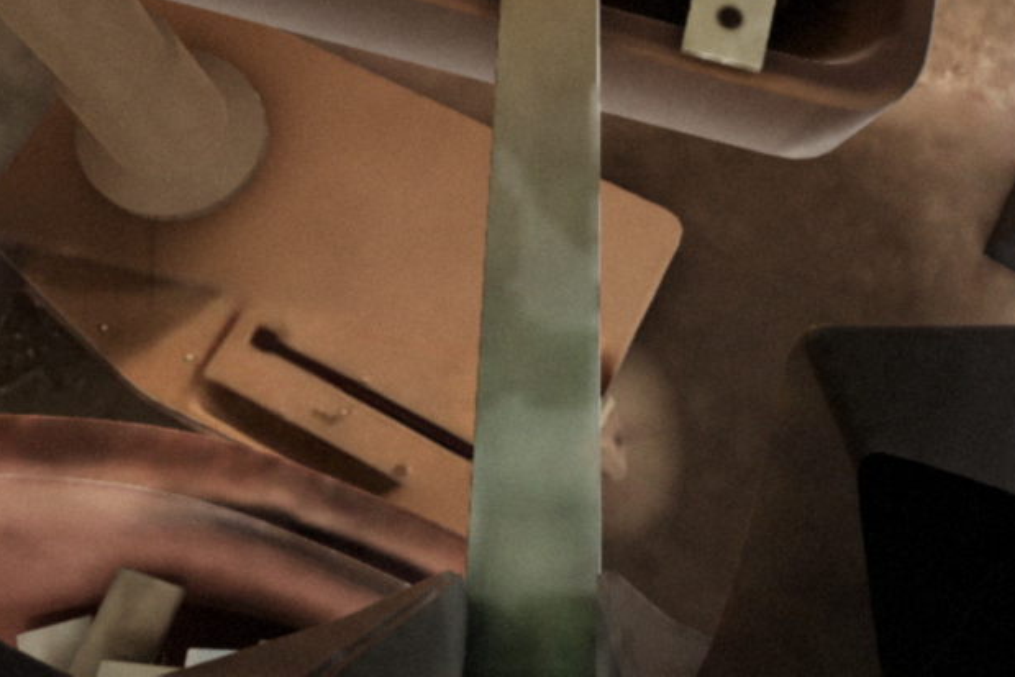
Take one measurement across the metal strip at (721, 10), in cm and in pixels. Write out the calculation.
Actual size ≈ 2.0 cm
Edge pixels: (689, 4), (771, 21)
Apparent size = sqrt((771 - 689)^2 + (21 - 4)^2) = 84 px
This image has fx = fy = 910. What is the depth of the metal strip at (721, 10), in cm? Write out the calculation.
Depth = focal length * actual size / apparent size = 910 * 2.0 / 84 = 21.7 cm
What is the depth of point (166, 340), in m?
0.92
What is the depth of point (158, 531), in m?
0.23
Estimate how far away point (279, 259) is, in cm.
94.6
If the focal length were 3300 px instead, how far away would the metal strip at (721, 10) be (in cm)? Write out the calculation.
Depth = focal length * actual size / apparent size = 3300 * 2.0 / 84 = 78.6 cm
